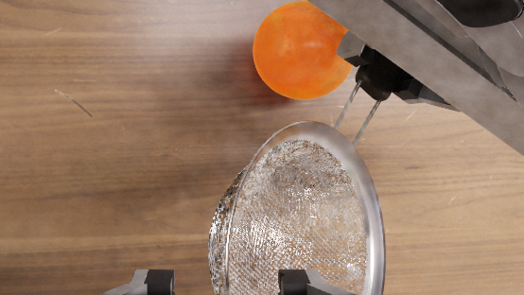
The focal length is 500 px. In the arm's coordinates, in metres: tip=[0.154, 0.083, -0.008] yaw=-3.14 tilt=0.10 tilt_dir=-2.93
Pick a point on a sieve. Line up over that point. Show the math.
Sieve: pixel (375, 79)
Spot straight below the gripper: (215, 250)
Offset right in the picture ≈ 0.099 m
Offset up in the picture ≈ 0.084 m
Picture right, in the arm's axes = (cos(yaw), sin(yaw)) = (cos(-3.14), sin(-3.14)) = (-1.000, -0.002)
Picture up, in the arm's axes = (-sin(yaw), cos(yaw)) = (0.002, -1.000)
Move = offset right × picture right + offset up × picture up = 0.099 × (-1.000, -0.002) + 0.084 × (0.002, -1.000) = (-0.099, -0.084) m
Target = tip + move = (0.154, 0.083) + (-0.099, -0.084) = (0.055, -0.001) m
Length of the move = √((-0.099)² + (-0.084)²) = 0.130 m
Lined up to begin with (within 0.02 m)? 0.130 ≥ 0.02, so no
